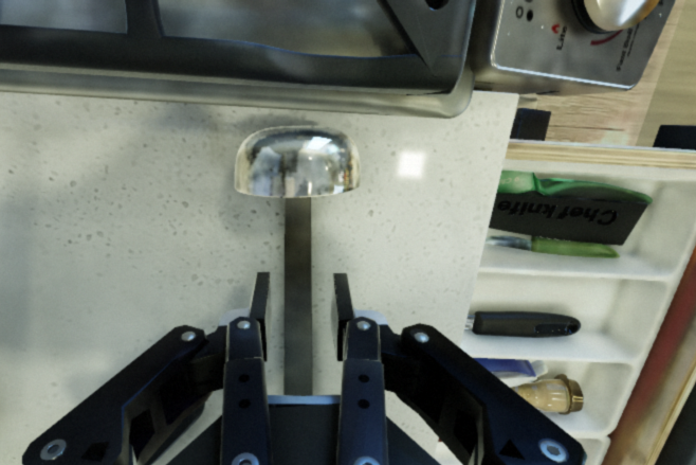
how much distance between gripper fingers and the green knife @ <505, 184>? 27.2cm
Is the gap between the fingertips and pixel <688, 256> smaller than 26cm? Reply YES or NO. NO
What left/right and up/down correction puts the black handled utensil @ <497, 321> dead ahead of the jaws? 20.3cm to the right, 14.2cm down
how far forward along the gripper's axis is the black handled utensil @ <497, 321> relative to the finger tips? 16.4cm
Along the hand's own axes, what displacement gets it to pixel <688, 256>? 35.1cm to the right, 6.1cm down, 15.3cm forward
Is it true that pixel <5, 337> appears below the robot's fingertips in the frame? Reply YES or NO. YES
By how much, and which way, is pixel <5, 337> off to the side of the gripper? 18.3cm to the left
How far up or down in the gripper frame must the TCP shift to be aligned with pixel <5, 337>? 5.5cm down
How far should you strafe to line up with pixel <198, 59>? 4.0cm to the left
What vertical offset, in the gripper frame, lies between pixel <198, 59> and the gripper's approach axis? 9.8cm up
